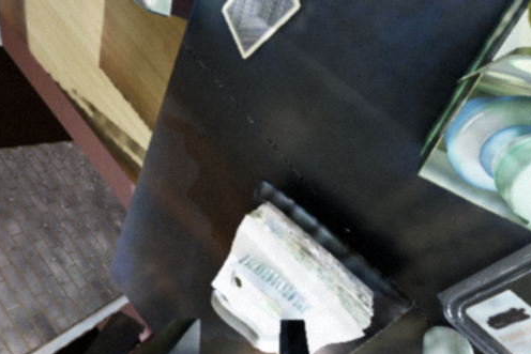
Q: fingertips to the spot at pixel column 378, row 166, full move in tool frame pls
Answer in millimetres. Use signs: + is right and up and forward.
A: (+112, +91, +171)
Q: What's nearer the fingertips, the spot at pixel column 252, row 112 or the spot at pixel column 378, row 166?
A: spot at pixel column 378, row 166
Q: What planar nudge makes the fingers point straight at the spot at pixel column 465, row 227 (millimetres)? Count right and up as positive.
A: (+189, +27)
